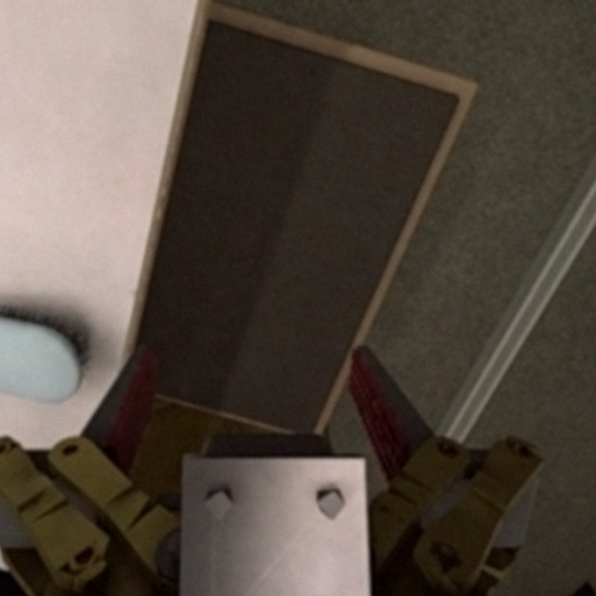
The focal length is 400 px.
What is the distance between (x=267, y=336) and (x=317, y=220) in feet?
0.626

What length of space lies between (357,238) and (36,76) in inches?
16.19

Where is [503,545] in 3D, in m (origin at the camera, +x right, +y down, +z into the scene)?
(0.056, 0.067, 0.132)

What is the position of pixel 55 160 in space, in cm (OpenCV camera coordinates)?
(-18.3, -10.4, 27.1)

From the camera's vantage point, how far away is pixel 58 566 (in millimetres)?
83

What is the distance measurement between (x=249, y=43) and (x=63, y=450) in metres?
0.473

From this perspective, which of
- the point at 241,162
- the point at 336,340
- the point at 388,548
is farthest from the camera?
the point at 336,340

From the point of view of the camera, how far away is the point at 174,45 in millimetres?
243

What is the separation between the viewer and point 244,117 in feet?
1.550

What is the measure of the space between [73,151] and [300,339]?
1.383ft

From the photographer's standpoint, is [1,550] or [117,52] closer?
[1,550]

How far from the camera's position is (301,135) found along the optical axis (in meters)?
0.488

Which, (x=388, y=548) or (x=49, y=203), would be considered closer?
(x=388, y=548)

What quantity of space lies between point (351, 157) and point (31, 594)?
1.618ft

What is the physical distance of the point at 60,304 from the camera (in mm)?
324

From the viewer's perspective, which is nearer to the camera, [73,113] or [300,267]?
[73,113]

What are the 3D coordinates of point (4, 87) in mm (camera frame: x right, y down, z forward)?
(-210, -151, 246)

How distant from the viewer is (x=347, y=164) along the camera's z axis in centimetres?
50.8

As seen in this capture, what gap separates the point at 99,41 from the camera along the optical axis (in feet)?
0.781

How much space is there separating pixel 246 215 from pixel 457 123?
0.944 feet

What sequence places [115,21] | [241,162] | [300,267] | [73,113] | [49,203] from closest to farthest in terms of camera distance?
[115,21]
[73,113]
[49,203]
[241,162]
[300,267]

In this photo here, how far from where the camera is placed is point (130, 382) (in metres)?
0.146

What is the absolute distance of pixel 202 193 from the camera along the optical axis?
51.0cm
